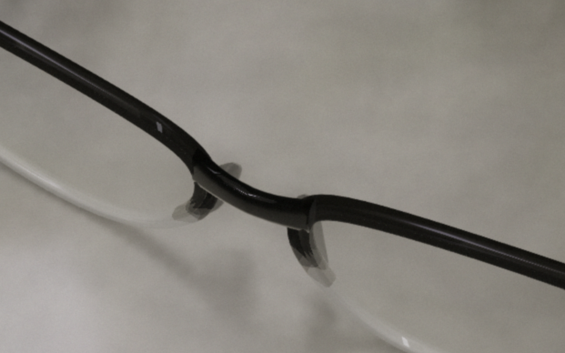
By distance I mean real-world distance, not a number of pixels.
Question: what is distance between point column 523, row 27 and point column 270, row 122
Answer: Close to 47 millimeters.

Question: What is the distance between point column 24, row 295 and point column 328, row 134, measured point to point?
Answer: About 58 millimeters, straight-line.

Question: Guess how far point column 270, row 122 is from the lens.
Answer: Depth: 432 millimeters.

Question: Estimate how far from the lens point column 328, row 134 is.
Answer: Around 431 millimeters.

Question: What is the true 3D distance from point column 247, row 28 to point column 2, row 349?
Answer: 71 millimeters or so.

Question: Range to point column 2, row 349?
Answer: 413 millimeters.

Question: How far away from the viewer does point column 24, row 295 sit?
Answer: Its depth is about 418 millimeters.

